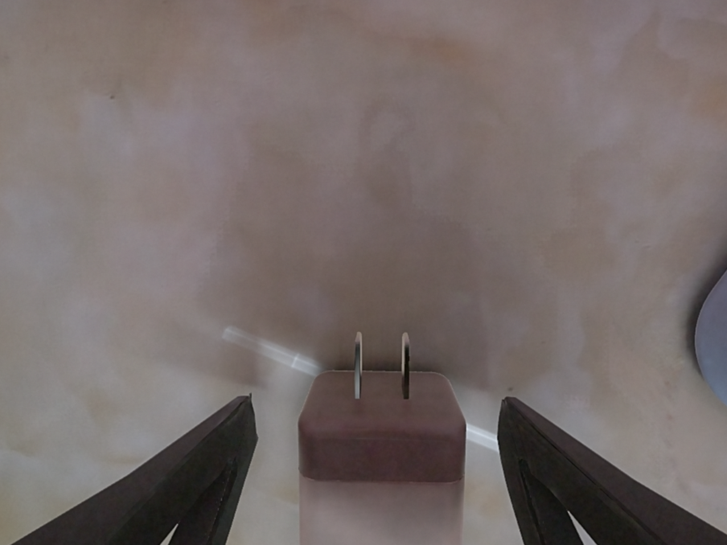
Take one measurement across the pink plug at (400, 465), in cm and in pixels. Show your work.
Actual span ≈ 3.9 cm
Endpoints: (298, 462), (464, 467)
Span in pixels = √((464 − 298)² + (467 − 462)²) = 166 px
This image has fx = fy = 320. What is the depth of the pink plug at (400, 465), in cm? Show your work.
Distance = focal length × actual span ÷ span in pixels = 320 × 3.9 ÷ 166 = 7.5 cm
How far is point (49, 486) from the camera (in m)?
0.105
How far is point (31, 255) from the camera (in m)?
0.098
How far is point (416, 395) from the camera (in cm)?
8.4
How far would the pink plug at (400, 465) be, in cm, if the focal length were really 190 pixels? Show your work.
Distance = focal length × actual span ÷ span in pixels = 190 × 3.9 ÷ 166 = 4.5 cm
